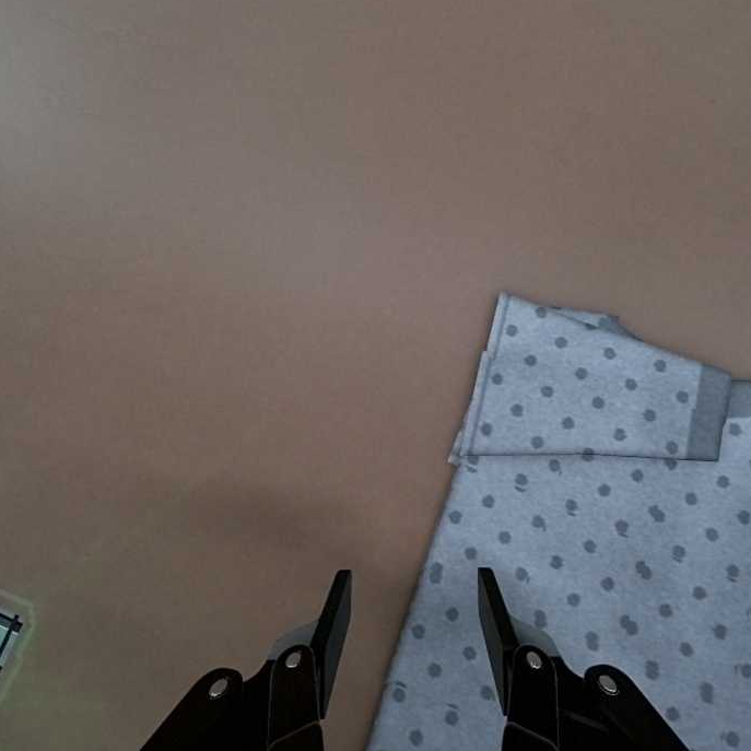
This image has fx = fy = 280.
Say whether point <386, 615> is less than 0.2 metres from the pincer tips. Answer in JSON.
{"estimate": true}

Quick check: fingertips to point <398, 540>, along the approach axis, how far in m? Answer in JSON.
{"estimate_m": 0.071}

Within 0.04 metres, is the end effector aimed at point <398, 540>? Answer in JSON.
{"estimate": true}

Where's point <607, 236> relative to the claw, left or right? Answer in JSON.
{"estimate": "right"}

